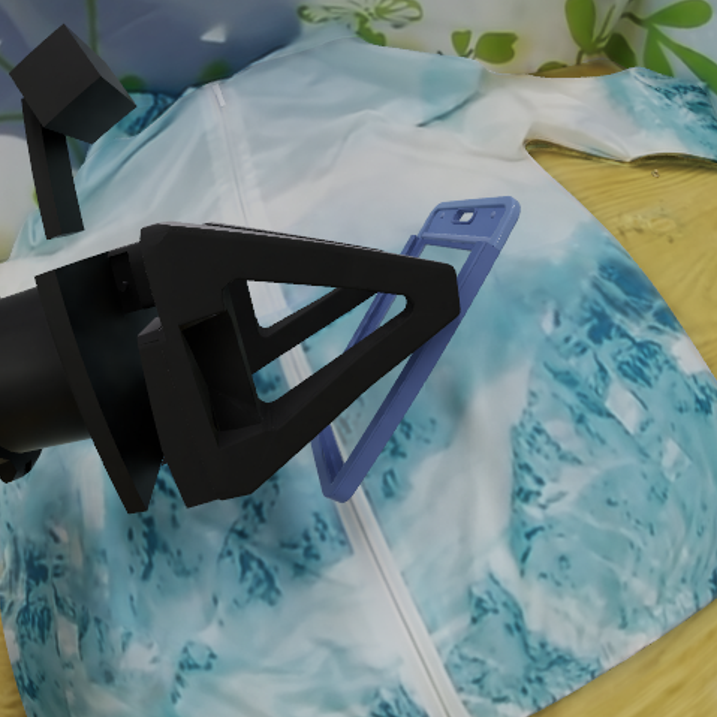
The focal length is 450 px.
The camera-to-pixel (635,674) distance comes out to 0.153 meters.
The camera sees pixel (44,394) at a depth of 0.109 meters.
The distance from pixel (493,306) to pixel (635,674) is 0.227 meters.
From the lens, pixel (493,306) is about 0.264 meters away.
